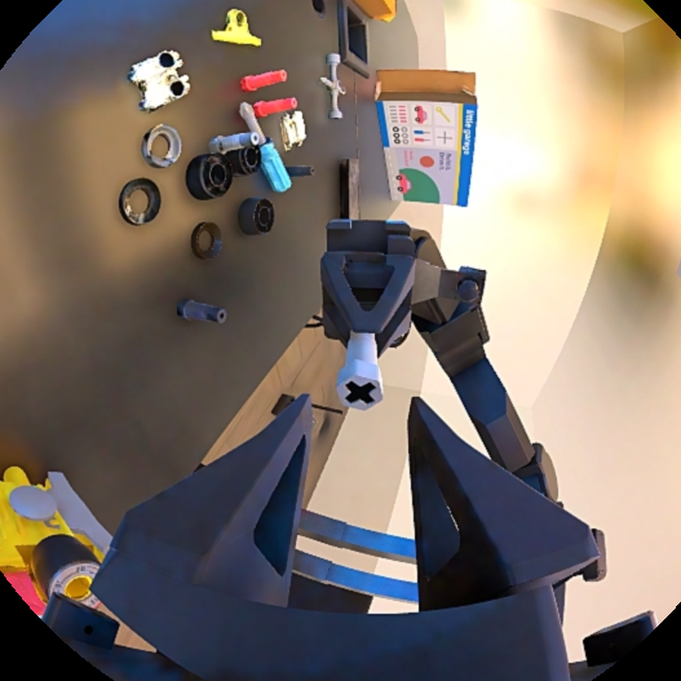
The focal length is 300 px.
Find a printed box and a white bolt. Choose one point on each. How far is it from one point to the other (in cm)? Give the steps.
Printed box: pixel (442, 131), depth: about 77.1 cm
White bolt: pixel (354, 389), depth: about 12.3 cm
Difference in the image plane: about 68.0 cm
Depth difference = 77.1 - 12.3 = 64.8 cm
Distance = sqrt(difference in the image plane^2 + depth difference^2) = sqrt(68.0^2 + 64.8^2) = 93.9 cm
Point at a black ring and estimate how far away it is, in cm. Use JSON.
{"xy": [153, 208], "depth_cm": 19.7}
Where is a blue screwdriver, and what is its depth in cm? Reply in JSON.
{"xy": [270, 159], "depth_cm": 31.2}
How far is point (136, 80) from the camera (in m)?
0.14
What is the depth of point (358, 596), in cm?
106.1
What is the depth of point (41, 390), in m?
0.12
